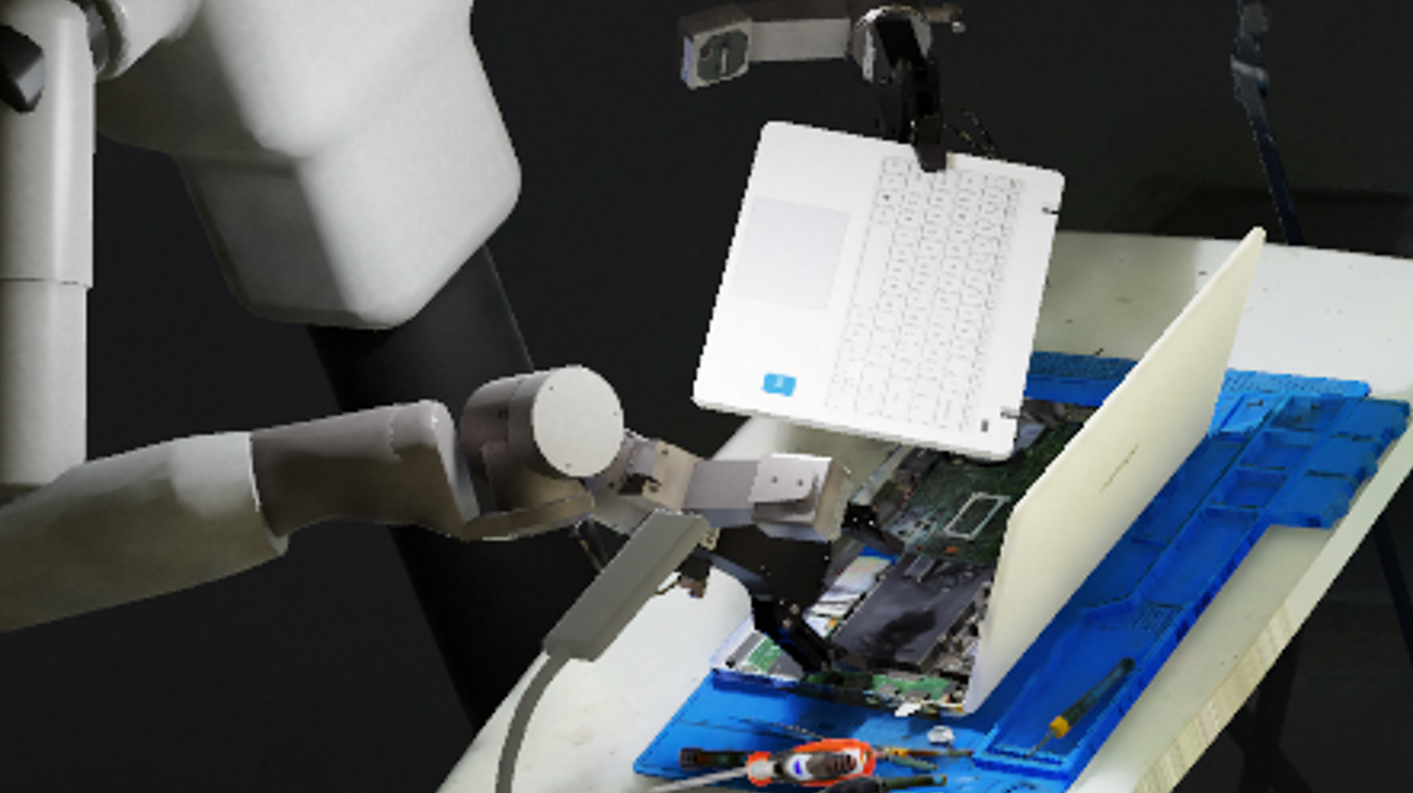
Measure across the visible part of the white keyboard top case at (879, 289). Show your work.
Actual span ≈ 19.8 cm
Edges: (729, 262), (1035, 317)
Span in the image = √((1035 - 729)² + (317 - 262)²) = 311 px
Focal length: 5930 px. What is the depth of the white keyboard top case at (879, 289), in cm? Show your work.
Depth = focal length × actual span / span in the image = 5930 × 19.8 / 311 = 377.5 cm
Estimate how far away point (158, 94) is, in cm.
369.4
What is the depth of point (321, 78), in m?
3.672
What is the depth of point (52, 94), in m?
3.533
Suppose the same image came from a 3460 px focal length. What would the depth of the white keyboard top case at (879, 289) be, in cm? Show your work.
Depth = focal length × actual span / span in the image = 3460 × 19.8 / 311 = 220.3 cm
